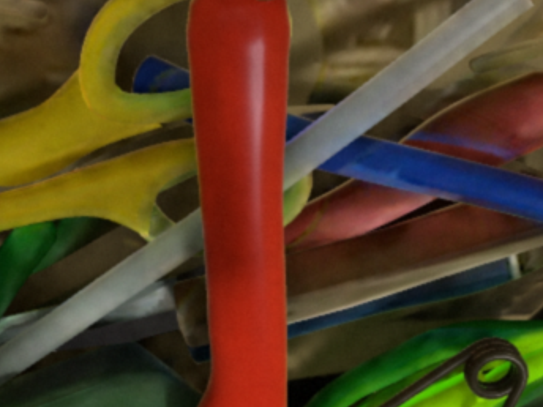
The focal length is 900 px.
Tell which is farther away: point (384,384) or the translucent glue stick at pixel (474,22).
point (384,384)
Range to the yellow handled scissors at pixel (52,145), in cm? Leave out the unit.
16.3
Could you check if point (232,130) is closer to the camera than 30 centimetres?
yep
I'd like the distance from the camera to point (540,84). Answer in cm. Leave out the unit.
17.1
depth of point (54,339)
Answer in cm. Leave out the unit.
18.5
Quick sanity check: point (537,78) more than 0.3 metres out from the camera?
nope
